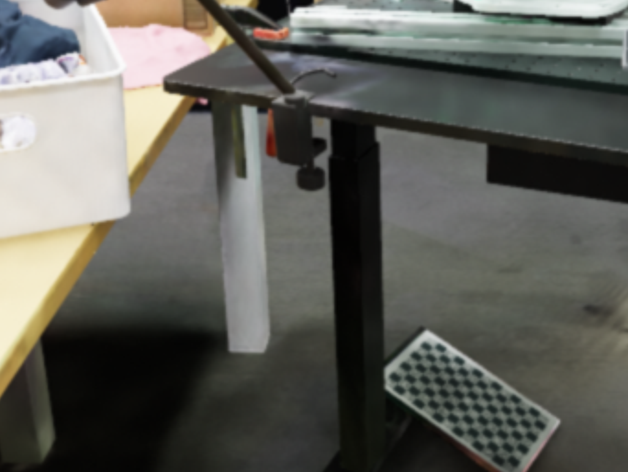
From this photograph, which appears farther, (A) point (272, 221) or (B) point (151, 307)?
(A) point (272, 221)

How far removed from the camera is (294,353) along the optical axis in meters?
2.326

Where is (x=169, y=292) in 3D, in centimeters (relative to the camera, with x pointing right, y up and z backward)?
(-33.1, -12.9, -258.7)

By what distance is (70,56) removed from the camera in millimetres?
1288

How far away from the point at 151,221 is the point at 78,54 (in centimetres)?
165.8

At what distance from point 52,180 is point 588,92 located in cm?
59.8

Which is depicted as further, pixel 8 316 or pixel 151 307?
pixel 151 307

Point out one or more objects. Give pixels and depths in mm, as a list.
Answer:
- chequered board (423, 392): 2006 mm

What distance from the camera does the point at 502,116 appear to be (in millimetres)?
1177

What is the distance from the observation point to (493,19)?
4.395ft

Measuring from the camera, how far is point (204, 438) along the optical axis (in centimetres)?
208.3

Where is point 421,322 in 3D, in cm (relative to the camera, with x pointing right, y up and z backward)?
(23.5, -18.6, -241.3)

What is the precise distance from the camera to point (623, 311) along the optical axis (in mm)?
2411

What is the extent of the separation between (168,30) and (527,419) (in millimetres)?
956

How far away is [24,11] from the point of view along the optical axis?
1404 mm

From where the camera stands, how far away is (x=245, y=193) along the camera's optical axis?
2.176 metres

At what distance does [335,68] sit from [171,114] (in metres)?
0.248

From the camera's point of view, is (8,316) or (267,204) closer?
(8,316)
